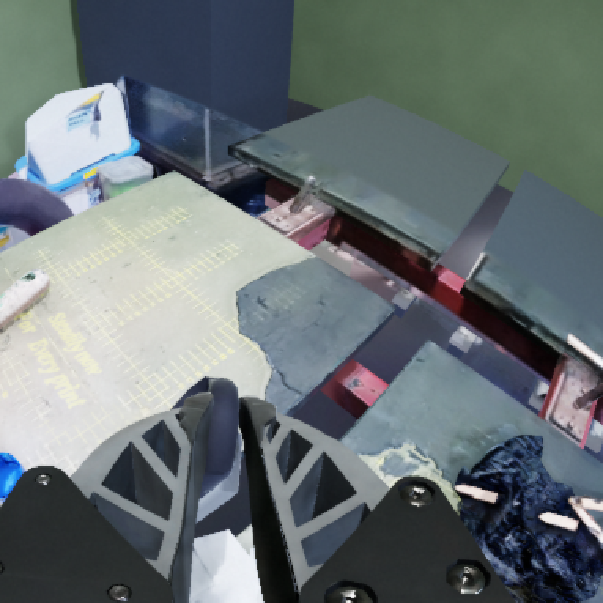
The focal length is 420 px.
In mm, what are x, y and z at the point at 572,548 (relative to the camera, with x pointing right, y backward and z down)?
(207, -234, 181)

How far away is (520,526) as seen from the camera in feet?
0.84

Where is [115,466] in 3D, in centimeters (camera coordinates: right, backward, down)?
(-3.2, -6.7, 3.1)

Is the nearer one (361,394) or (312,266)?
(361,394)

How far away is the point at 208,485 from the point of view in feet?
0.34

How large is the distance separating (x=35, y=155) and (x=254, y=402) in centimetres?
145.3

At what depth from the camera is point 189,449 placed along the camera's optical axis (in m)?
0.07

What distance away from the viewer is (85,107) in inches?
50.40

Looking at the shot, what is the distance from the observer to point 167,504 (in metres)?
0.07

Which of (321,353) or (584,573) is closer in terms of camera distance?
(584,573)

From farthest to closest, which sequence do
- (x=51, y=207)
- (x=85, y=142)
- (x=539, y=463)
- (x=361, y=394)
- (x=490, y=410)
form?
(x=85, y=142)
(x=51, y=207)
(x=361, y=394)
(x=490, y=410)
(x=539, y=463)

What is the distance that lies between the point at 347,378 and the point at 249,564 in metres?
0.23

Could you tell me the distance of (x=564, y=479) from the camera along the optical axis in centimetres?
33.3

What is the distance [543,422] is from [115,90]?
172.6 centimetres

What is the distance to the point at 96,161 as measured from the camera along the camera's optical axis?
4.861 ft

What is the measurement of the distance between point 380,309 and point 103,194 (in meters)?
1.42

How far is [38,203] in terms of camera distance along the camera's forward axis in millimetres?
1197
